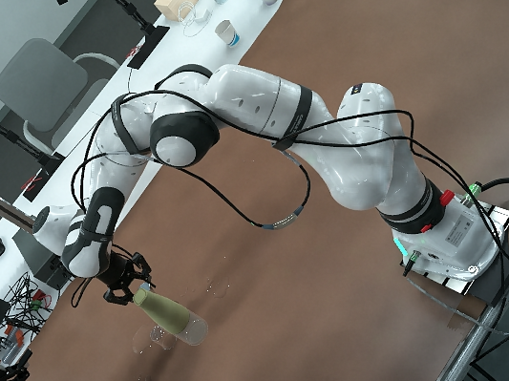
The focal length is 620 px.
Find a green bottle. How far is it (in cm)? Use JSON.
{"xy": [195, 330], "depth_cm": 154.7}
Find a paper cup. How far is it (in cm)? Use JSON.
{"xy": [224, 34], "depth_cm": 219.5}
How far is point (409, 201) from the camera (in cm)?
117.2
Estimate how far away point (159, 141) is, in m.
1.034
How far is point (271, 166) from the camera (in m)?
1.779
